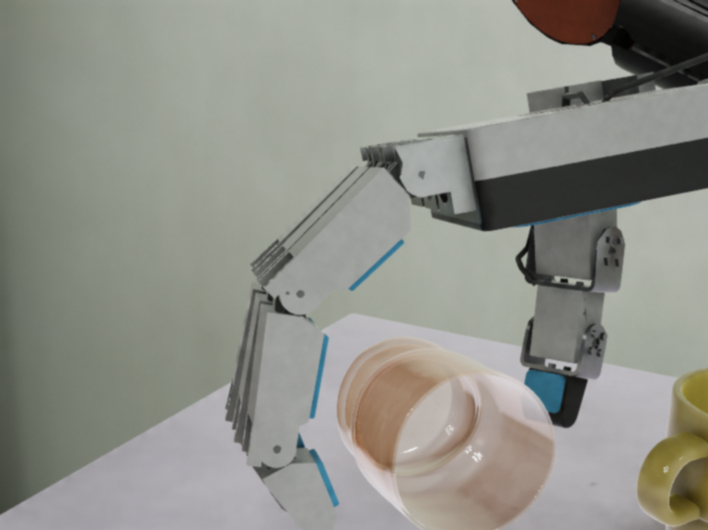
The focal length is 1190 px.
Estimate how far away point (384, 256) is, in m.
0.432
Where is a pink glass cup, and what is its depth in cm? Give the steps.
Location: (442, 403)
Edge pixels: (338, 389), (542, 491)
Apparent size = √((542 - 338)² + (491 - 389)²) = 228 px
Actual size ≈ 11.0 cm
Depth = focal length · actual size / apparent size = 1190 · 11.0 / 228 = 57.4 cm
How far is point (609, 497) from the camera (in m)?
0.591
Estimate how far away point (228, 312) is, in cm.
133.5
